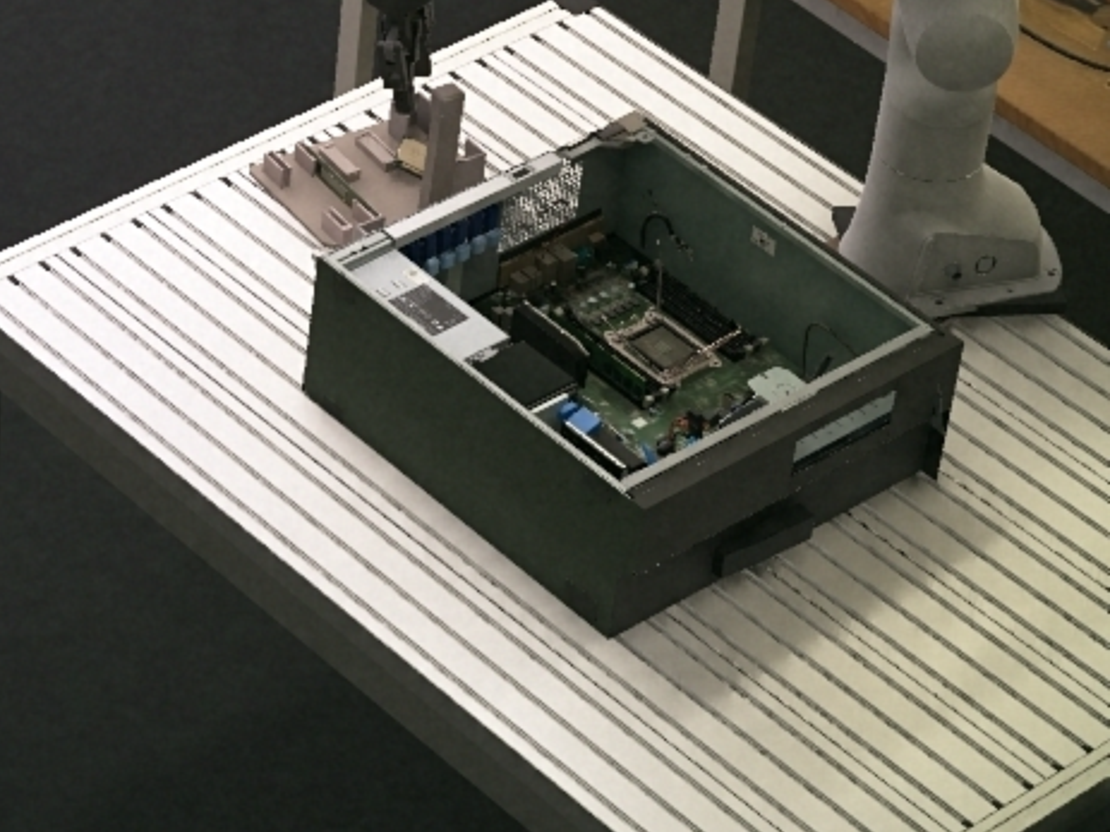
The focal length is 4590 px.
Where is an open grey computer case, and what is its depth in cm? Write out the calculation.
Location: (533, 473)
Opposite edges: (431, 204), (824, 522)
Span in pixels = sqrt((824 - 431)^2 + (522 - 204)^2) = 506 px
True span: about 48.5 cm
Distance from the camera = focal length * true span / span in pixels = 4590 * 48.5 / 506 = 440.0 cm
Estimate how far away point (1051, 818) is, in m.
4.089
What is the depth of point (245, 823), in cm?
512.6
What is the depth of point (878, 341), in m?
4.407
